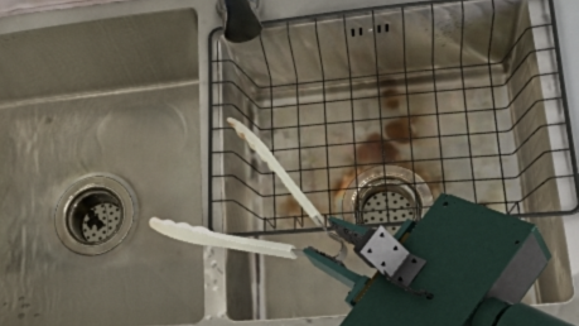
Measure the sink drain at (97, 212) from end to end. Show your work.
Actual size ≈ 11.2 cm
Edge pixels: (64, 246), (123, 187)
Size in the image = √((123 - 64)² + (246 - 187)²) = 83 px
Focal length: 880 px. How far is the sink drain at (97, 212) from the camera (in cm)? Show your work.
Depth = focal length × actual size / size in the image = 880 × 11.2 / 83 = 118.7 cm
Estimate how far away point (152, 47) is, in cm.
112.3
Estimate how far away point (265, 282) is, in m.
1.093
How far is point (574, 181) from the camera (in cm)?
86.6
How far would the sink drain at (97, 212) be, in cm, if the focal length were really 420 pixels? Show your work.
Depth = focal length × actual size / size in the image = 420 × 11.2 / 83 = 56.7 cm
